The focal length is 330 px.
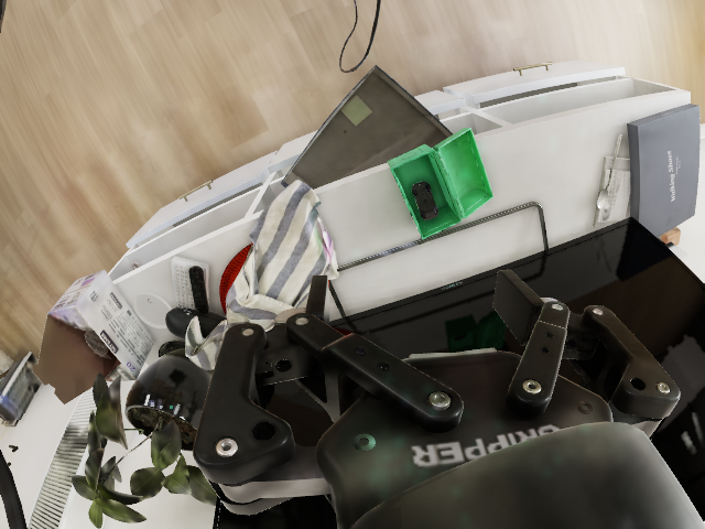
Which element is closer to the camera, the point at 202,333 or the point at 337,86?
the point at 202,333

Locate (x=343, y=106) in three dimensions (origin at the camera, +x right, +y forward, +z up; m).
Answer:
(-0.021, 0.676, 0.350)

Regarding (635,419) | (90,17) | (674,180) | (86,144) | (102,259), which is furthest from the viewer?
(102,259)

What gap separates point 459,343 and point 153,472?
0.662 m

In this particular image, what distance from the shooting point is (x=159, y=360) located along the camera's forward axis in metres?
0.688

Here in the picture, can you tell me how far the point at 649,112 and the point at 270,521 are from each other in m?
1.058

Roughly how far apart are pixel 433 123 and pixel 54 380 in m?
1.081

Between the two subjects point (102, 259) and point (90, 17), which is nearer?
point (90, 17)

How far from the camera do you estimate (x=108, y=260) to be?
4.372 feet

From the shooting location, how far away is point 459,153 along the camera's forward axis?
0.531m

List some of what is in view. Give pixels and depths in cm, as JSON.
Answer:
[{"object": "green storage box", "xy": [462, 181], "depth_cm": 55.6}, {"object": "flat shoebox", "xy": [672, 195], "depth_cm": 52.0}, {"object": "toy car", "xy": [420, 187], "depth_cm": 55.1}, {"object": "small white keyboard", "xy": [182, 274], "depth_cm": 63.4}, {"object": "potted plant", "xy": [176, 403], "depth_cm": 59.5}, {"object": "cardboard box", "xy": [101, 325], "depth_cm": 59.8}]

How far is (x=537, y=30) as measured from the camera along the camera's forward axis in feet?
2.786

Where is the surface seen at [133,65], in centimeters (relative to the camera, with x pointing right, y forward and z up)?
(-80.2, 87.2, 72.9)

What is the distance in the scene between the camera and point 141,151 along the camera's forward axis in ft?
3.487

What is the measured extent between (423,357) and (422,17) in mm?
1149

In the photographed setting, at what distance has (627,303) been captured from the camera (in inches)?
16.91

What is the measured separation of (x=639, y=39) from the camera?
31.05 inches

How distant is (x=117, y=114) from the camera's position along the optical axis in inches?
38.00
